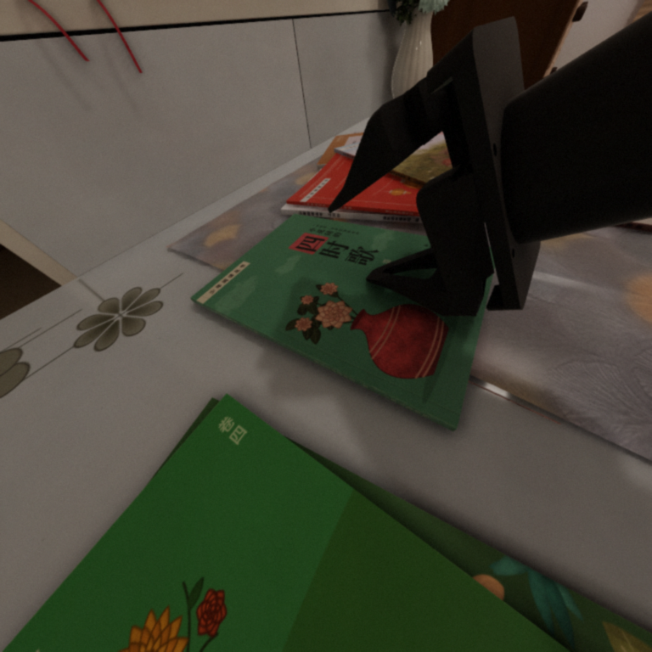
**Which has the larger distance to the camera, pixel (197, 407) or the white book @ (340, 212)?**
the white book @ (340, 212)

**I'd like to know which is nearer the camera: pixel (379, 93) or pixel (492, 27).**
pixel (492, 27)

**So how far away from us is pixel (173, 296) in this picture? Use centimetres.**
22.1 centimeters

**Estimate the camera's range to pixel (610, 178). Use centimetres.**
6.3 centimeters

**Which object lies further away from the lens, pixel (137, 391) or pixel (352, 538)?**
pixel (137, 391)

